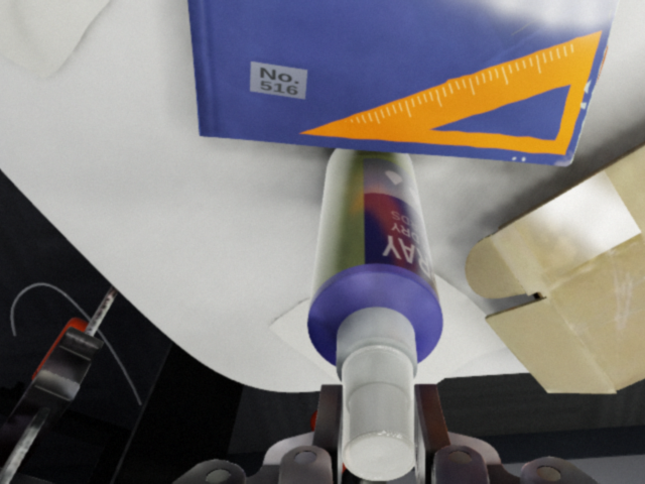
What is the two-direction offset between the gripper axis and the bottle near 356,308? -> 0.3 in to the left and 1.0 in up
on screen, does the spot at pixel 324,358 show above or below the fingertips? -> above
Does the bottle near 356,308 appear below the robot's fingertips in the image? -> no
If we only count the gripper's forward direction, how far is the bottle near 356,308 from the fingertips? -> 1.0 in
